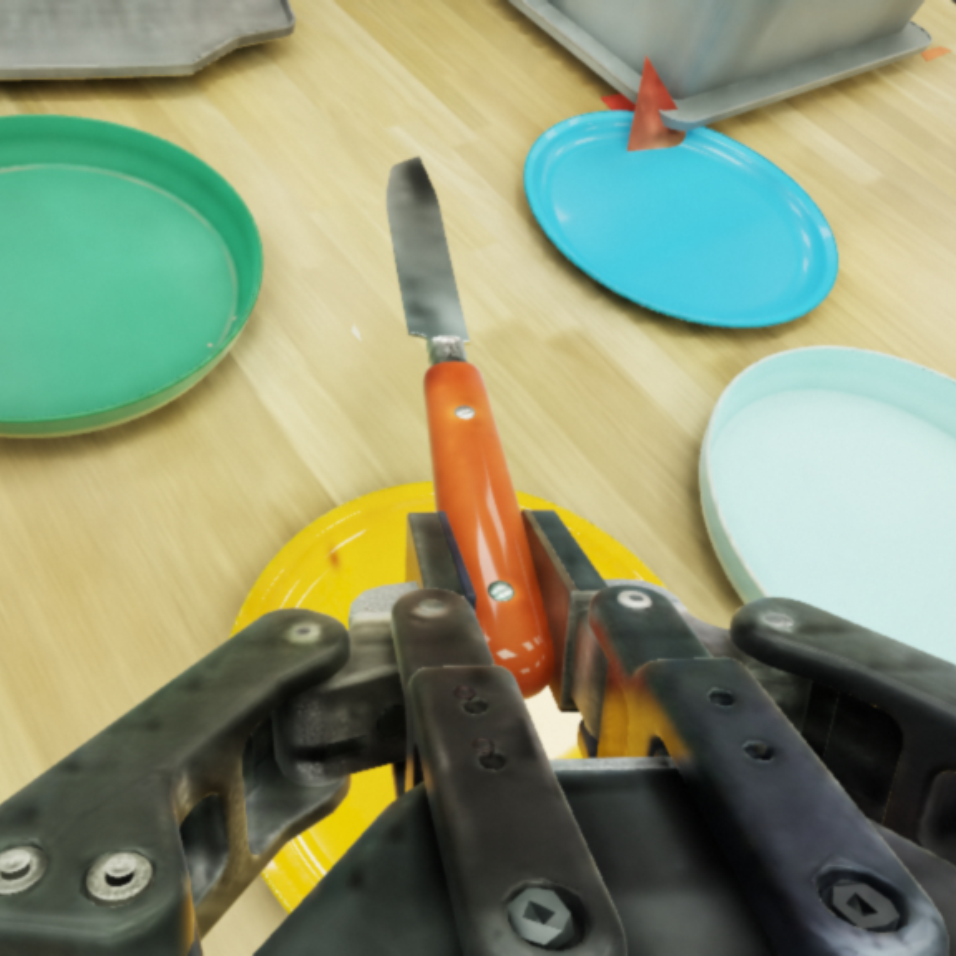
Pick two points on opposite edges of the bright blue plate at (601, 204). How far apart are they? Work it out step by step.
True span ≈ 17.7 cm
Edges: (532, 145), (829, 293)
Apparent span = √((829 - 532)² + (293 - 145)²) = 332 px
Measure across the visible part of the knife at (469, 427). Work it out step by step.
True span ≈ 1.6 cm
Edges: (428, 439), (496, 421)
Apparent span = √((496 - 428)² + (439 - 421)²) = 70 px
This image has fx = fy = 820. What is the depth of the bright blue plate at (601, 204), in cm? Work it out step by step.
Distance = focal length × true span / apparent span = 820 × 17.7 / 332 = 43.7 cm
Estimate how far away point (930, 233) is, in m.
0.49
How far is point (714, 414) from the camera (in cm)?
34.9
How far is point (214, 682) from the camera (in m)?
0.10
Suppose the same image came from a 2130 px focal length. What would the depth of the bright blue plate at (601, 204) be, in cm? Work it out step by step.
Distance = focal length × true span / apparent span = 2130 × 17.7 / 332 = 113.6 cm
